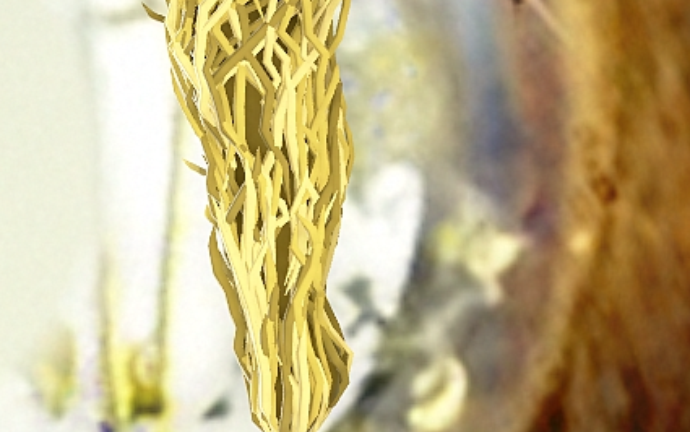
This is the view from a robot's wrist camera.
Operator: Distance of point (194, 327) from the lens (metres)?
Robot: 0.282 metres.
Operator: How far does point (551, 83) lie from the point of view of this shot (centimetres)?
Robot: 26.3 centimetres.
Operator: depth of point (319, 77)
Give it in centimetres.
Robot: 26.1 centimetres.
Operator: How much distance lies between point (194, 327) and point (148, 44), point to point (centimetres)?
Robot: 7.2 centimetres.
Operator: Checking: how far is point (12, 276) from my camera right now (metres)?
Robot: 0.281 metres.
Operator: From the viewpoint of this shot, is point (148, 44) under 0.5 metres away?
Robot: Yep.
